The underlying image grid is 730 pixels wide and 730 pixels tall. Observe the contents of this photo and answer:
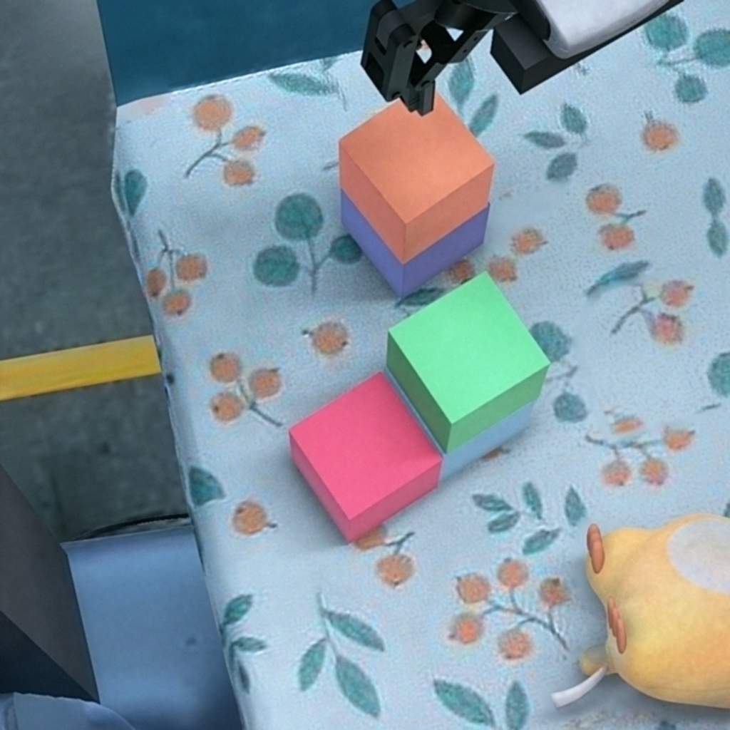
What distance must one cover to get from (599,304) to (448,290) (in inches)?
4.12

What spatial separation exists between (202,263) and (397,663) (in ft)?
1.003

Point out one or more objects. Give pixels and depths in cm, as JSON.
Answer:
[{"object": "pinkish-red cube", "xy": [368, 439], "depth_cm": 112.4}, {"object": "orange cube", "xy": [430, 165], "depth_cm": 110.7}, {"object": "yellow plush toy", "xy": [658, 627], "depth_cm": 105.4}, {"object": "green cube", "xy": [499, 366], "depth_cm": 106.7}]

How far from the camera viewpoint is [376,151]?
111.0 cm

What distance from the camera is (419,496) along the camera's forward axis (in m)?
1.178

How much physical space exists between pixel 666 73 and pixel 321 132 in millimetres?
252

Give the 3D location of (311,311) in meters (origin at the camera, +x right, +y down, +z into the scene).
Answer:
(-0.036, -0.036, 1.225)

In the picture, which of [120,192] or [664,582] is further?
[120,192]

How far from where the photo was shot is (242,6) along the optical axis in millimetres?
1298

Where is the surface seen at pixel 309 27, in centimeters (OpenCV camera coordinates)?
(-4.0, -24.4, 129.3)

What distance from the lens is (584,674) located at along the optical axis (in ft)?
3.773

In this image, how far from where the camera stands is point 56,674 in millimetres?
1378

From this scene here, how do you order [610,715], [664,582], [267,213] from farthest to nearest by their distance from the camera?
[267,213] > [610,715] > [664,582]

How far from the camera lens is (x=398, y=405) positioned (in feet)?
3.712

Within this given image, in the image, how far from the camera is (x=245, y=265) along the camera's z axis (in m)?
1.235

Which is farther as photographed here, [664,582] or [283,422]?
[283,422]

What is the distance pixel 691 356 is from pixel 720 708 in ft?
0.776

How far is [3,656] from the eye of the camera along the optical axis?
4.137 ft
